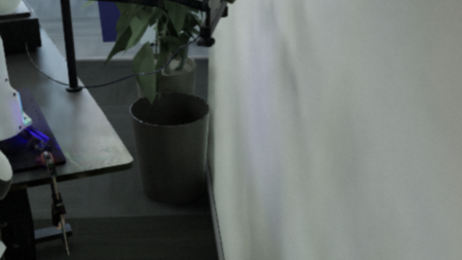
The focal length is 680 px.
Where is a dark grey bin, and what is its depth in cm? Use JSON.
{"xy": [169, 171], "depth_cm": 305.8}
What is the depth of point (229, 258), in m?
2.478
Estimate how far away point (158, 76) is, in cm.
292.7
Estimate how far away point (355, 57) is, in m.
0.873
